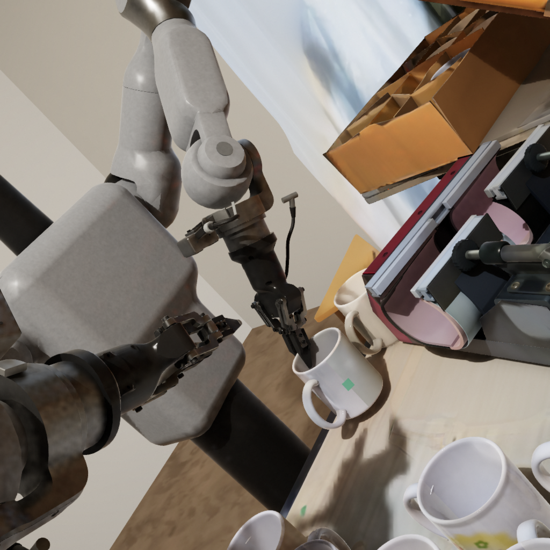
Can you tell me which is farther away, the surface at (13, 529) or the surface at (26, 201)?
A. the surface at (13, 529)
B. the surface at (26, 201)
B. the surface at (26, 201)

Could you estimate how far the white mug at (351, 383) is from the camera?
A. 22.2 centimeters
B. 79.8 centimeters
C. 42.0 centimeters
B. 79.8 centimeters

Identify whichever of the surface at (35, 359) and the surface at (292, 482) lies farther from the camera.
A. the surface at (292, 482)
B. the surface at (35, 359)
A. the surface at (292, 482)

Guess how far the surface at (432, 465) is from the lens.
A. 209.1 centimeters
B. 54.3 centimeters
C. 410.3 centimeters
D. 106.6 centimeters
B. 54.3 centimeters

The white mug at (351, 383) is how far from the surface at (13, 529)?
A. 28.9 centimeters
B. 53.9 centimeters
B. 53.9 centimeters

I need the actual distance from the surface at (525, 161) to the surface at (26, 201), not the on-screen one.
A. 68.1 centimeters
B. 130.4 centimeters
A. 68.1 centimeters

Along the viewing direction, how far away is the surface at (78, 330)?
A. 82.2 centimeters
B. 49.2 centimeters
C. 229.7 centimeters
D. 137.4 centimeters
A. 82.2 centimeters

